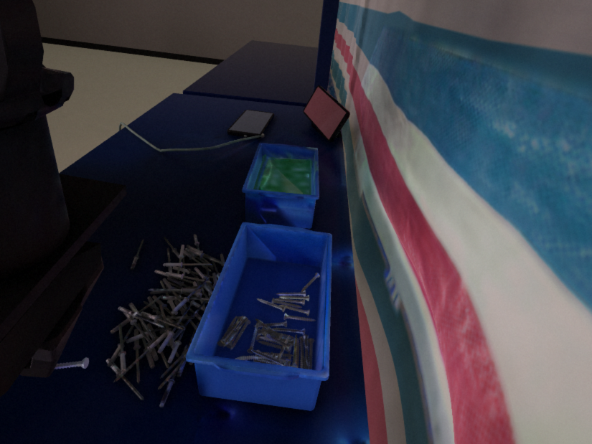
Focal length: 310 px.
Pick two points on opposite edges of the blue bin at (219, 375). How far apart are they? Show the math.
Real size ≈ 15.3 cm
Edge pixels: (252, 402), (277, 224)
Size in the image = √((277 - 252)² + (402 - 224)²) = 180 px
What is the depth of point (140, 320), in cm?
26.0
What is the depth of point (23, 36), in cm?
7.2
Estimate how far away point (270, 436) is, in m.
0.21
